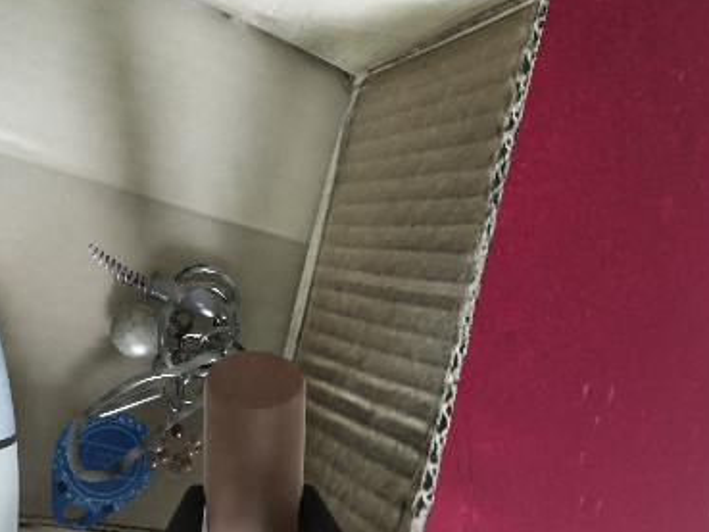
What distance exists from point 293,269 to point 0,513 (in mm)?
101

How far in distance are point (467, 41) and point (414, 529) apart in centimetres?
11.4

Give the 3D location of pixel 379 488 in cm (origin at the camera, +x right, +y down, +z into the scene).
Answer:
(0.5, 5.0, 13.5)

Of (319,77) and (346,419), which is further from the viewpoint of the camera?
(319,77)

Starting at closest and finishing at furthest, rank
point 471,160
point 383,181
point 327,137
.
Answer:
point 471,160
point 383,181
point 327,137

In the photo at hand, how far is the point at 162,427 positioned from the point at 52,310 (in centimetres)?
4.1

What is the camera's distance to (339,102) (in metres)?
0.192

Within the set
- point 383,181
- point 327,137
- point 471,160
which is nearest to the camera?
point 471,160

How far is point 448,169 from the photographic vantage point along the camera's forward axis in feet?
0.496

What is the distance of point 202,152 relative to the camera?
6.59 inches

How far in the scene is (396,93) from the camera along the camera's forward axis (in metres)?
0.177

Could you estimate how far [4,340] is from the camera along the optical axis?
13.7 centimetres

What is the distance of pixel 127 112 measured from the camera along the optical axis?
157 mm

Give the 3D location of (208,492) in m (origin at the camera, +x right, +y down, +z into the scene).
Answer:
(-0.023, 0.037, 0.092)

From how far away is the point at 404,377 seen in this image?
0.459ft

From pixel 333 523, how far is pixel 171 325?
88mm

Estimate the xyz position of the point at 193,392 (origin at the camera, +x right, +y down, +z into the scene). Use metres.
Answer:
(-0.045, 0.036, 0.163)

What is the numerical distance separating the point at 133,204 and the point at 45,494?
3.13 inches

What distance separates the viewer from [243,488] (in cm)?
8.7

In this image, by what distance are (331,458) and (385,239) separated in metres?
0.057

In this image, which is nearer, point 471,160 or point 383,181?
point 471,160

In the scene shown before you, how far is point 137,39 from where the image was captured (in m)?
0.159
